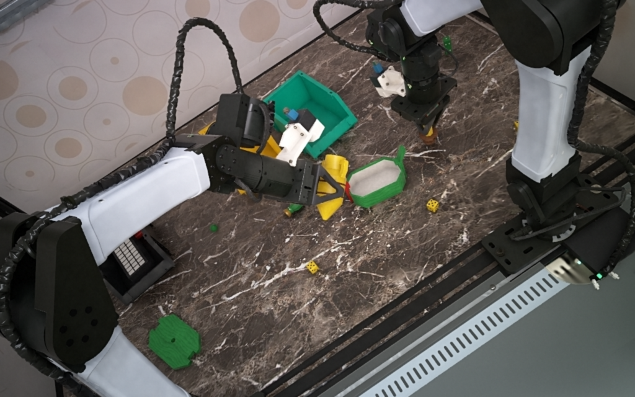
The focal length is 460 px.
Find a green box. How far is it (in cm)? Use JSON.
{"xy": [385, 170], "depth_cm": 88.3}
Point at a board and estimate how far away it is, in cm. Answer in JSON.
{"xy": [174, 356], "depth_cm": 81.0}
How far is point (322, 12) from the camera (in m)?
1.208
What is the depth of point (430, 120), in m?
0.771
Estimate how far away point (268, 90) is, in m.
1.139
